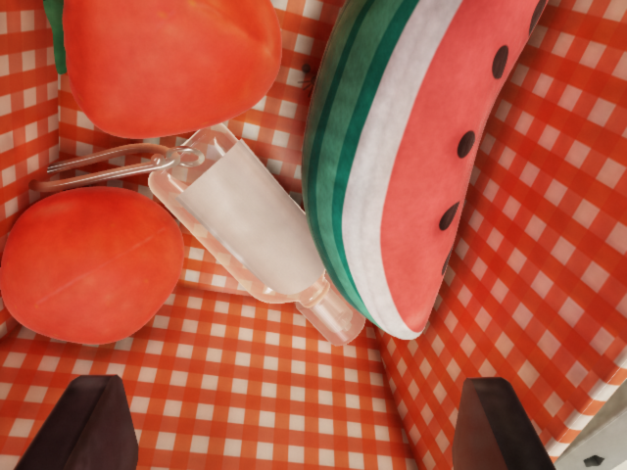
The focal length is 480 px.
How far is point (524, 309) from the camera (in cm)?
12.8
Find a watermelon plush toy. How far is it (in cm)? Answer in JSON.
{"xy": [399, 66], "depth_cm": 10.7}
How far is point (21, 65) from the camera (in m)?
0.13
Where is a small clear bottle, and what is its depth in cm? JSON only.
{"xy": [263, 260], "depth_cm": 16.4}
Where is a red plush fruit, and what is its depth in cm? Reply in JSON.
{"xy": [74, 286], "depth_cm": 13.4}
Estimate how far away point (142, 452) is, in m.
0.15
